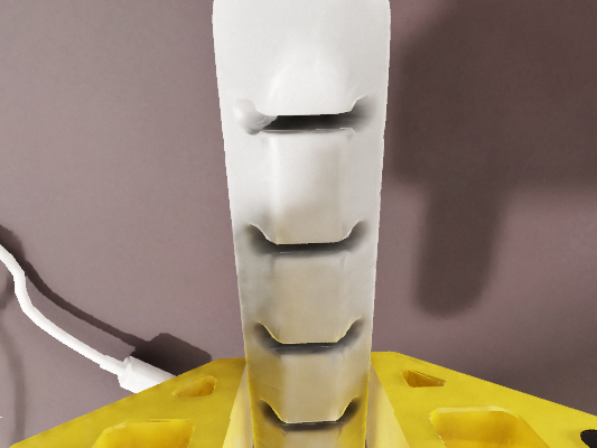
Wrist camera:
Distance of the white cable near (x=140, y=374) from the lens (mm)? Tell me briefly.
Seen from the camera, the white cable near (x=140, y=374) lies at a depth of 164 mm.
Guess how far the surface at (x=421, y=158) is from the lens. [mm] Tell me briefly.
The surface at (x=421, y=158) lies at roughly 146 mm from the camera.
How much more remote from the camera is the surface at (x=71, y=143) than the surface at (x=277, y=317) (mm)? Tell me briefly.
The front-to-back separation from the surface at (x=277, y=317) back to the surface at (x=71, y=143) is 72 mm.
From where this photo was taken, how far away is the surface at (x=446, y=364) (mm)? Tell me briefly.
The surface at (x=446, y=364) is at a depth of 184 mm.
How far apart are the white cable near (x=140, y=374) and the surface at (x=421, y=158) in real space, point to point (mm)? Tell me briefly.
Going straight from the white cable near (x=140, y=374) to the surface at (x=421, y=158) covers 101 mm.
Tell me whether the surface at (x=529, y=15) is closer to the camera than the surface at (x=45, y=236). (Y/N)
Y
